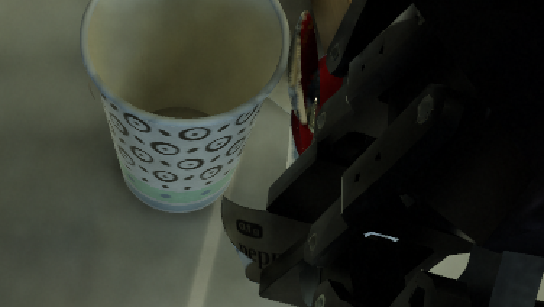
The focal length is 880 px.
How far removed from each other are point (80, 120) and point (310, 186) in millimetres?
247

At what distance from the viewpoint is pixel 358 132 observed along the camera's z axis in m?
0.24

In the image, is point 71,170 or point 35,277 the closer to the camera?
point 35,277

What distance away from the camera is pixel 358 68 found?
0.22 meters

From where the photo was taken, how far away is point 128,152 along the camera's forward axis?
0.40m

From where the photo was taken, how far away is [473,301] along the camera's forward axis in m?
0.17

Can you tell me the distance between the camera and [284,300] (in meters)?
0.26

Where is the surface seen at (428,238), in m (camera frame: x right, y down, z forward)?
(0.036, 0.019, 0.206)

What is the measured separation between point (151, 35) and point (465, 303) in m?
0.29

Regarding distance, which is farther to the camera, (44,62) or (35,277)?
(44,62)

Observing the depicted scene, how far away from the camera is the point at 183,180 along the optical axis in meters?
0.41

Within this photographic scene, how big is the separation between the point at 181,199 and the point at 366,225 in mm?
240

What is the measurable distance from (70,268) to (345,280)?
250mm

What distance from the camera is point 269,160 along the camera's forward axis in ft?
1.56

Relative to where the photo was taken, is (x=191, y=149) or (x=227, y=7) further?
(x=227, y=7)

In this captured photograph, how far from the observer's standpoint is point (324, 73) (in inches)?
14.88

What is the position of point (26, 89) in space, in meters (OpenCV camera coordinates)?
(-0.135, -0.036, 0.479)
